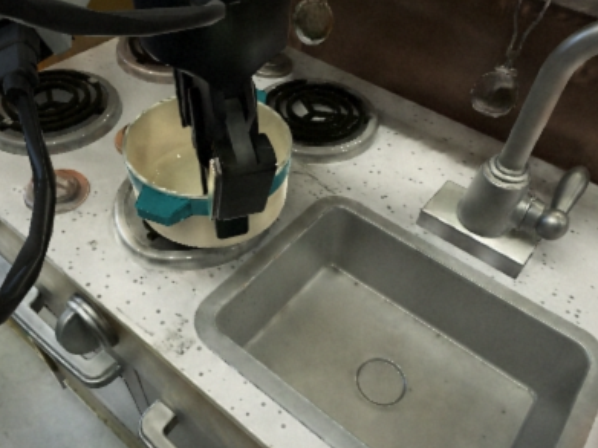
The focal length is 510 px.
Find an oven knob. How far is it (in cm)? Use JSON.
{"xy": [80, 341], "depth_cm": 40.9}
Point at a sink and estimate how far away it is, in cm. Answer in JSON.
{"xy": [467, 419], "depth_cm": 39.3}
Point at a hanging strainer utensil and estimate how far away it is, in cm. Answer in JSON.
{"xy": [312, 6], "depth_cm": 50.3}
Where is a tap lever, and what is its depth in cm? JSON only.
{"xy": [546, 230], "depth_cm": 37.5}
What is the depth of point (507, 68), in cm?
41.3
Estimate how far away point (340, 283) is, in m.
0.471
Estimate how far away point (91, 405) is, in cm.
85.8
